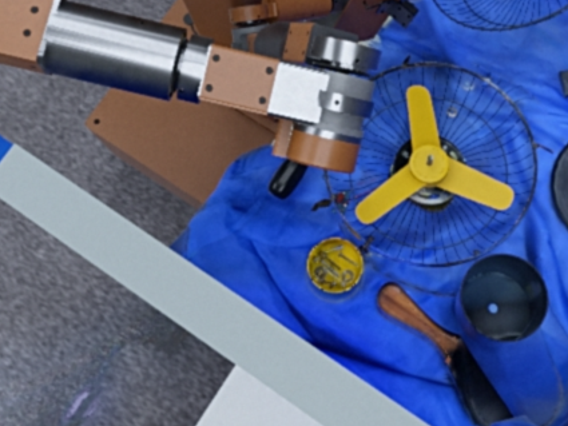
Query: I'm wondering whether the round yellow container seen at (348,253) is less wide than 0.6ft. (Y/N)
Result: Y
